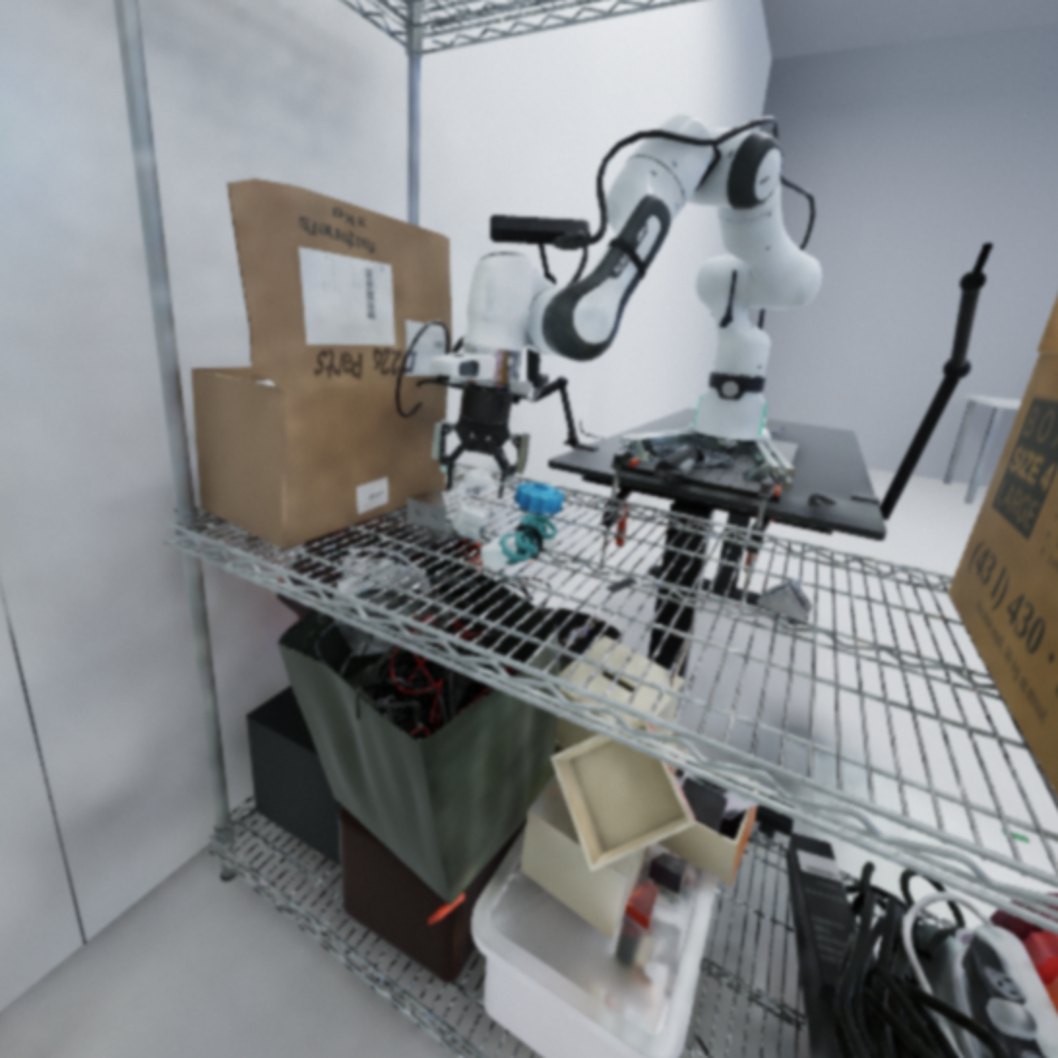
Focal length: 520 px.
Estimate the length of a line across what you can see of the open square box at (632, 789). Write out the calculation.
Actual size ≈ 12.4 cm
Endpoints: (569, 812), (674, 774)
Size in pixels = √((674 - 569)² + (812 - 774)²) = 112 px
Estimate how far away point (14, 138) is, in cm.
58.8
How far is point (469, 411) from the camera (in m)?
0.748
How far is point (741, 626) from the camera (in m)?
1.916
